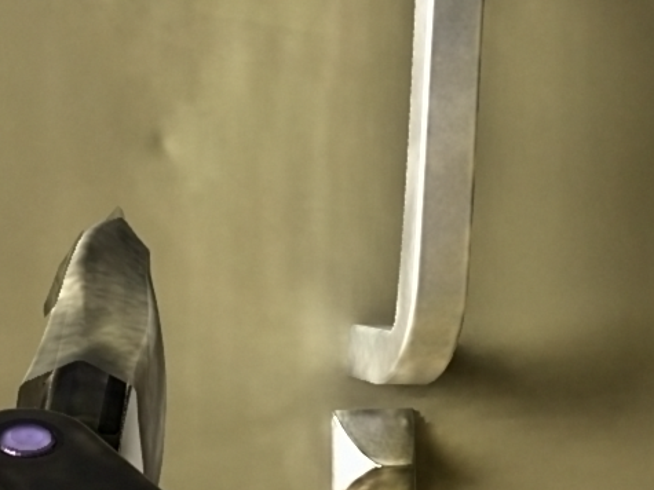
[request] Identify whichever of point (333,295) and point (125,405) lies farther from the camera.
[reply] Point (333,295).
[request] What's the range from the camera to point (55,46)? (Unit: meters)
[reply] 0.242 m.
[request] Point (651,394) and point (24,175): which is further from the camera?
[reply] Point (651,394).
